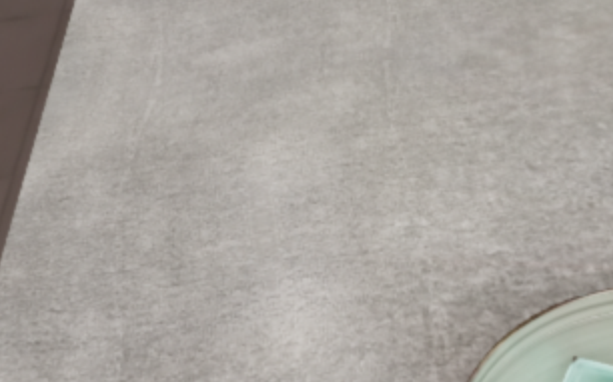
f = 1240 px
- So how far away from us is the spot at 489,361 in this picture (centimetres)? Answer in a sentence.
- The spot at 489,361 lies at roughly 60.6 cm from the camera.
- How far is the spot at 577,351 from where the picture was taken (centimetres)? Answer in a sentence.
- Looking through the camera, the spot at 577,351 is about 64.7 cm away.
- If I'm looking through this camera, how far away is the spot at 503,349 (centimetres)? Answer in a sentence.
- The spot at 503,349 sits 61.3 cm from the camera.
